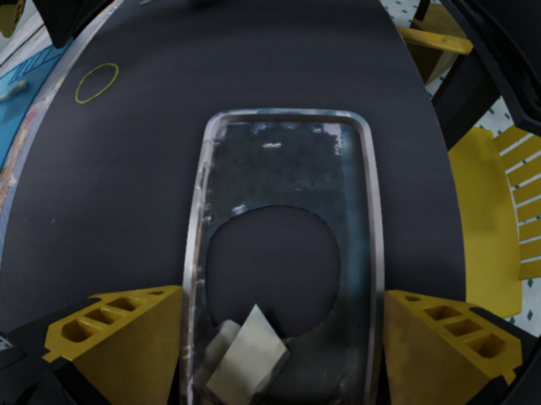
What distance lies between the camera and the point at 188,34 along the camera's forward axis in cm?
15.9

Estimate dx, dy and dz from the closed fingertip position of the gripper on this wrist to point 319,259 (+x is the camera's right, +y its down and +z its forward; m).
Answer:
(0.015, -0.016, 0.008)

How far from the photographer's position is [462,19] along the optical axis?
0.521 ft

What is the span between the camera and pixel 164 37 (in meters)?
0.161

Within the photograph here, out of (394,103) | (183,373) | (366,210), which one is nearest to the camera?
(183,373)

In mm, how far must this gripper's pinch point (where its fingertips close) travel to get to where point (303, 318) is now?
12

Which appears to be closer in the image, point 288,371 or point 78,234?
point 288,371

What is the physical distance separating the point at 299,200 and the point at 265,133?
38 mm

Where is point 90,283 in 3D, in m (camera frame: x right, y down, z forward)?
(-0.094, 0.042, 0.101)

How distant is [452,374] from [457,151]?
574 mm

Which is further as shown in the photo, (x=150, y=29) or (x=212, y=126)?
(x=150, y=29)

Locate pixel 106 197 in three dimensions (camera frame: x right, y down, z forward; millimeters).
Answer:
(-90, -3, 116)

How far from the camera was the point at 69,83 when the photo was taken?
0.158m

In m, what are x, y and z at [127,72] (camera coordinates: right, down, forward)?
(-0.109, -0.099, 0.150)

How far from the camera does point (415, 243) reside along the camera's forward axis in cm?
9.8

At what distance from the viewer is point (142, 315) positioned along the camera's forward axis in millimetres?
62

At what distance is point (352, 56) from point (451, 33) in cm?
133.9

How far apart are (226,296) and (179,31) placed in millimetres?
199

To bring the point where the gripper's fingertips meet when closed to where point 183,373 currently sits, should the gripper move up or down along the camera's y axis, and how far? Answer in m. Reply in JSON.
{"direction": "down", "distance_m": 0.029}

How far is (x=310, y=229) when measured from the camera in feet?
0.342

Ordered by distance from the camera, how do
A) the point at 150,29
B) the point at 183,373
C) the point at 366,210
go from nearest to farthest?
the point at 183,373 → the point at 366,210 → the point at 150,29

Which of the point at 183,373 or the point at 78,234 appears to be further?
the point at 78,234

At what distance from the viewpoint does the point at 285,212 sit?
0.352 ft

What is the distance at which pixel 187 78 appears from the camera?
0.458ft

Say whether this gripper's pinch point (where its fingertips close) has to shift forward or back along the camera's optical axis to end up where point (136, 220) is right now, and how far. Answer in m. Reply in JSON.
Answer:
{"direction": "forward", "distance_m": 0.019}

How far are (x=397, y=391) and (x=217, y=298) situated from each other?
80mm

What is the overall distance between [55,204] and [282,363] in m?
0.159
